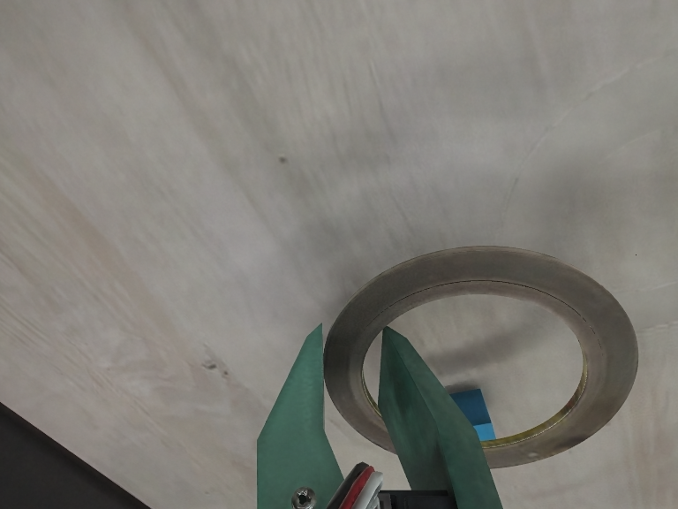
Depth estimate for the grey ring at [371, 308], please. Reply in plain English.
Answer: The grey ring at [371, 308] sits about 11.7 centimeters away.
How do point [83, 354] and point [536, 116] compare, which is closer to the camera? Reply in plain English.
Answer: It's point [536, 116].
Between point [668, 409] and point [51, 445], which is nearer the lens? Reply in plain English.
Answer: Should be point [668, 409].
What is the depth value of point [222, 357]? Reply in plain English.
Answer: Estimated at 18.6 centimeters.
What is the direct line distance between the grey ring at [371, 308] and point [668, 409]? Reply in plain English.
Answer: I'd say 17.9 centimeters.
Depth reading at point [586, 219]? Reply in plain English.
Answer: It's 13.7 centimeters away.
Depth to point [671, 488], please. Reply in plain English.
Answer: I'd estimate 21.6 centimeters.
